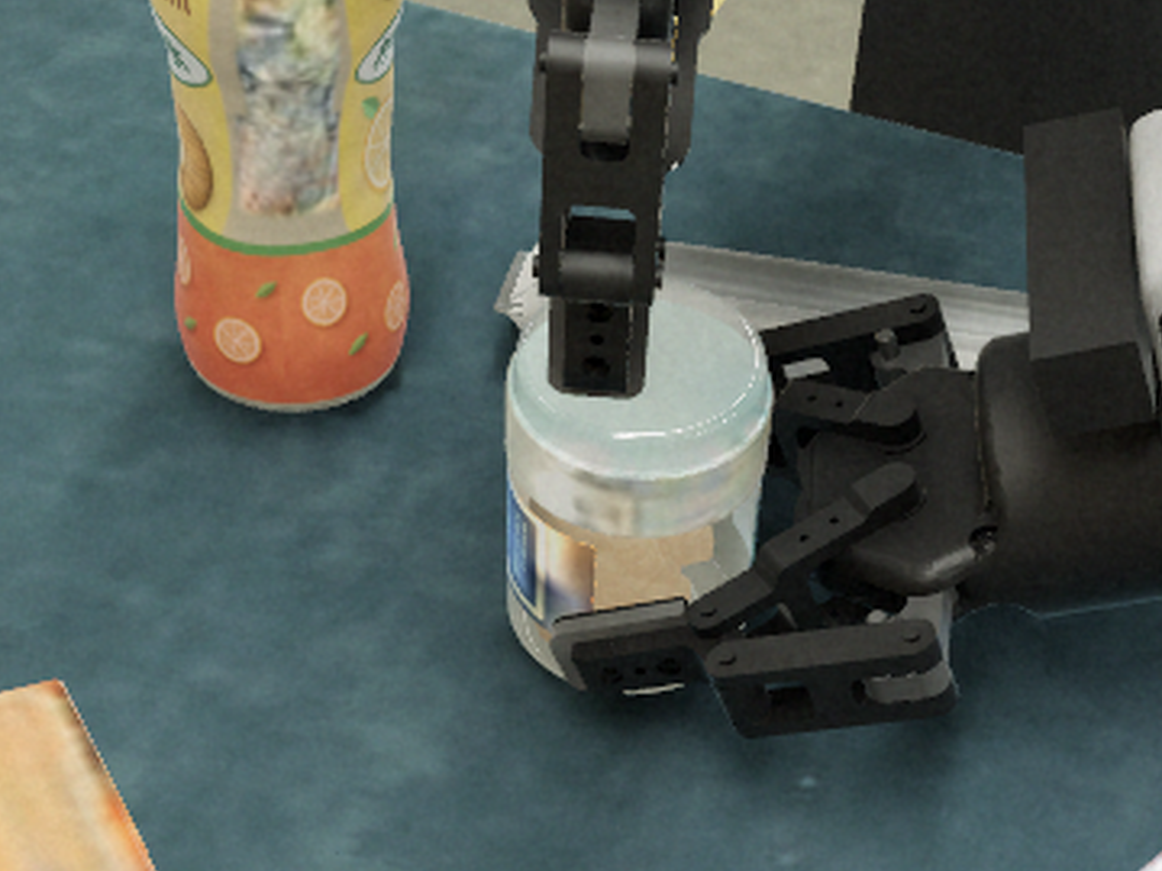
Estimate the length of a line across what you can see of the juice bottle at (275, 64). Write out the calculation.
Actual size ≈ 5.8 cm
Edge pixels: (171, 65), (393, 63)
Size in pixels = √((393 − 171)² + (65 − 63)²) = 222 px
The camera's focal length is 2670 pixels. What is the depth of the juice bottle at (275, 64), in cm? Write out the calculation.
Distance = focal length × actual size ÷ size in pixels = 2670 × 5.8 ÷ 222 = 69.8 cm
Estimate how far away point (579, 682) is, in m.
0.701
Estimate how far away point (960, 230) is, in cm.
89.1
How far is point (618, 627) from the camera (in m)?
0.686
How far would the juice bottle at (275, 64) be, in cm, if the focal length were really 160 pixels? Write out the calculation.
Distance = focal length × actual size ÷ size in pixels = 160 × 5.8 ÷ 222 = 4.2 cm
